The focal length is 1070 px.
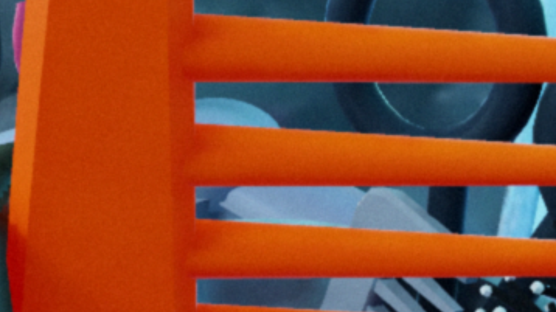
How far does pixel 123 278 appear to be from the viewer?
0.061 meters

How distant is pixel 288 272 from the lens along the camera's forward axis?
6.2 cm

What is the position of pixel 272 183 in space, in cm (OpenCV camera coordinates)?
(0.0, 0.2, 5.8)

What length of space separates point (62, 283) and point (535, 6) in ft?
0.255

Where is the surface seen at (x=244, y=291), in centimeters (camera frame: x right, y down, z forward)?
(-0.5, 2.0, 16.1)

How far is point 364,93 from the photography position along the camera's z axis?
140mm

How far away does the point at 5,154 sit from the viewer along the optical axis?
6.8 centimetres

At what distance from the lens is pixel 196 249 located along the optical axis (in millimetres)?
61

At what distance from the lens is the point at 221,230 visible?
0.061 metres

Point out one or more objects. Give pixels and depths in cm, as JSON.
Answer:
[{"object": "orange comb", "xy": [125, 79], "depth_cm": 5.3}]

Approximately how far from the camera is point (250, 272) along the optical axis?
62 mm

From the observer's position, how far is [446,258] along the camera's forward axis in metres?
0.062
